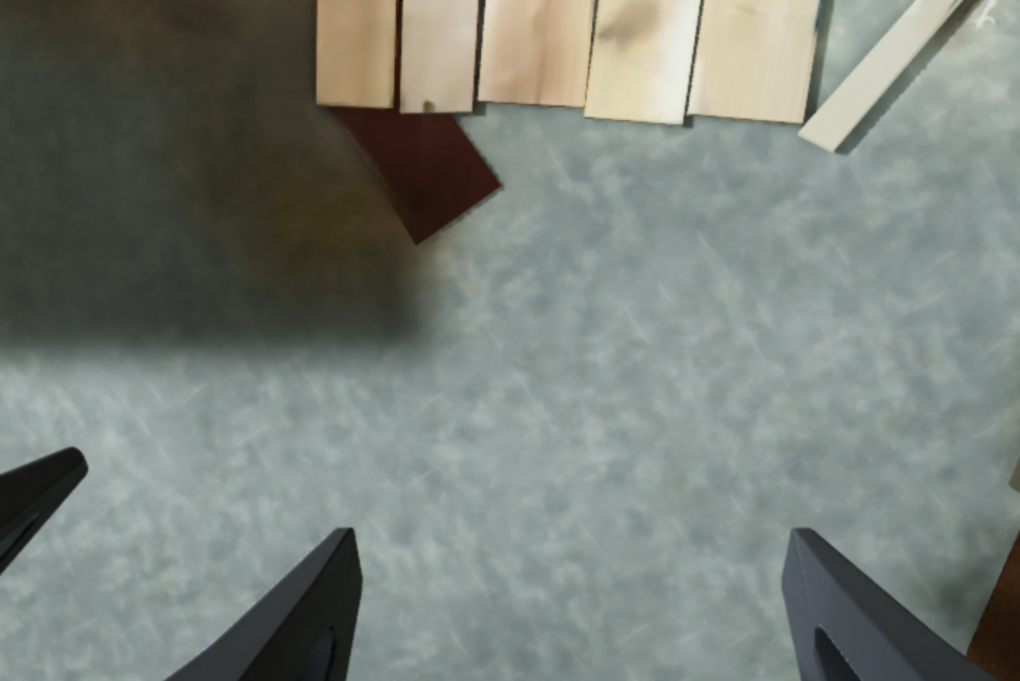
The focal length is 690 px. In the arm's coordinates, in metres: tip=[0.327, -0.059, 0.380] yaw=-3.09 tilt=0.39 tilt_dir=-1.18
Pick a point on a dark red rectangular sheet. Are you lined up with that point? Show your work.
Dark red rectangular sheet: pixel (409, 145)
Spot straight below the gripper: (628, 304)
Error right in the image: about -0.145 m
Error up in the image: about 0.103 m
Image right, in the arm's axes = (cos(yaw), sin(yaw)) = (cos(-3.09), sin(-3.09)) = (-0.999, -0.052)
Image up, in the arm's axes = (-sin(yaw), cos(yaw)) = (0.052, -0.999)
Move = error right * image right + error up * image up = -0.145 * (-0.999, -0.052) + 0.103 * (0.052, -0.999) = (0.150, -0.095) m
Goal = tip + move = (0.327, -0.059) + (0.150, -0.095) = (0.477, -0.154) m
Length of the move = sqrt(0.150^2 + (-0.095)^2) = 0.178 m
Lined up (within 0.02 m)? 0.178 >= 0.02, so no
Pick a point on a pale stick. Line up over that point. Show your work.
Pale stick: pixel (912, 36)
Spot straight below the gripper: (628, 304)
Error right in the image: about 0.162 m
Error up in the image: about 0.161 m
Image right, in the arm's axes = (cos(yaw), sin(yaw)) = (cos(-3.09), sin(-3.09)) = (-0.999, -0.052)
Image up, in the arm's axes = (-sin(yaw), cos(yaw)) = (0.052, -0.999)
Move = error right * image right + error up * image up = 0.162 * (-0.999, -0.052) + 0.161 * (0.052, -0.999) = (-0.153, -0.169) m
Goal = tip + move = (0.327, -0.059) + (-0.153, -0.169) = (0.174, -0.228) m
Length of the move = sqrt((-0.153)^2 + (-0.169)^2) = 0.228 m
Lined up to begin with (within 0.02 m)? 0.228 >= 0.02, so no
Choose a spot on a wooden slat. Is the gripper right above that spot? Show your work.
Wooden slat: pixel (434, 29)
Spot straight below the gripper: (628, 304)
Error right in the image: about -0.126 m
Error up in the image: about 0.175 m
Image right, in the arm's axes = (cos(yaw), sin(yaw)) = (cos(-3.09), sin(-3.09)) = (-0.999, -0.052)
Image up, in the arm's axes = (-sin(yaw), cos(yaw)) = (0.052, -0.999)
Move = error right * image right + error up * image up = -0.126 * (-0.999, -0.052) + 0.175 * (0.052, -0.999) = (0.135, -0.168) m
Goal = tip + move = (0.327, -0.059) + (0.135, -0.168) = (0.462, -0.227) m
Length of the move = sqrt(0.135^2 + (-0.168)^2) = 0.216 m
Lined up (within 0.02 m)? 0.216 >= 0.02, so no
